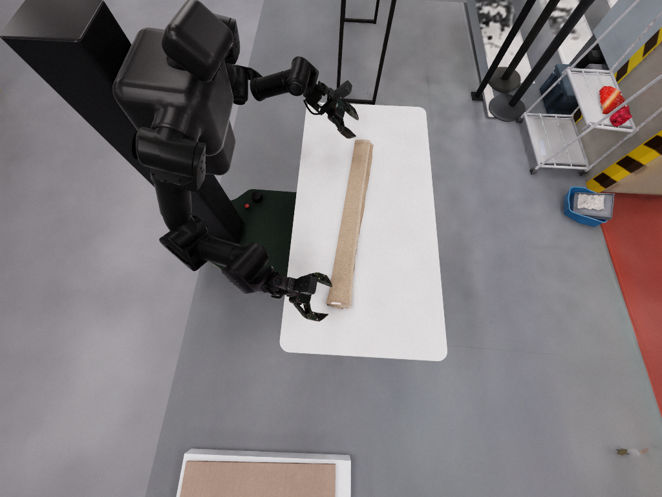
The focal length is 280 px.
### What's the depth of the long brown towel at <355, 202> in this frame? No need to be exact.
1.2 m

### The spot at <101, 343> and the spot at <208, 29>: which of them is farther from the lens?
the spot at <101, 343>

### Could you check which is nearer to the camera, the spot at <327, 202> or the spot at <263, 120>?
the spot at <327, 202>

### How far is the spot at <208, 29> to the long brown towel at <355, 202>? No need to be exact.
0.7 m

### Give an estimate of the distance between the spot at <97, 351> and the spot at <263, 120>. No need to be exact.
2.0 m

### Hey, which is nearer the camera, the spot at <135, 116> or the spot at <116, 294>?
the spot at <135, 116>

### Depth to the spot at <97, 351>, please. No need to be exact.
1.7 m

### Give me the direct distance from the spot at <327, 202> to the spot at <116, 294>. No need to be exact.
1.6 m

